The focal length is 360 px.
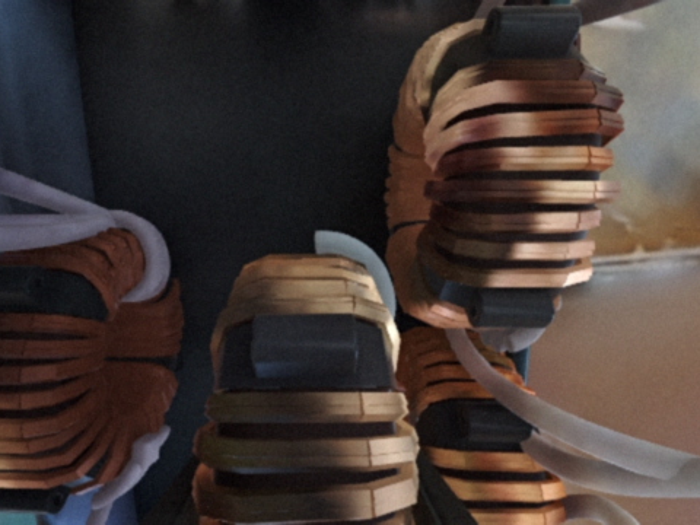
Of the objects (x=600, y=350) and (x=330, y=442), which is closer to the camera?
(x=330, y=442)

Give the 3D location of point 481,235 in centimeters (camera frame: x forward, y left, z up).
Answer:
(10.3, -3.5, 0.7)

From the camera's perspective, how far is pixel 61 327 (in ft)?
0.349

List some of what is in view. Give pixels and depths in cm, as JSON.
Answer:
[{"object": "toroid", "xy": [344, 432], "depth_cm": 7.1}]

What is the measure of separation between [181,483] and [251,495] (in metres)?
0.024

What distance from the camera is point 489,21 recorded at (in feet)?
0.339

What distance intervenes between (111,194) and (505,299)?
0.686 feet

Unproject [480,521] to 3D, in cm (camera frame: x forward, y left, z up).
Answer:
(12.0, -4.0, -8.1)

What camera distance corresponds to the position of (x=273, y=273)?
9.6 cm

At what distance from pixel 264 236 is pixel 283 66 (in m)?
0.093

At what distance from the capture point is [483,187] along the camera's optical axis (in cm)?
9.5

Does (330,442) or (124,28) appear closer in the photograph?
(330,442)

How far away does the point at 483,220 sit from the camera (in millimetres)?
99

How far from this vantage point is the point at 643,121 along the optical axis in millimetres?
218

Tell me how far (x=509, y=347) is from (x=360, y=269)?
6.4 centimetres

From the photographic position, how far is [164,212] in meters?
0.202

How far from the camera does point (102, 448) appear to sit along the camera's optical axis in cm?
12.1
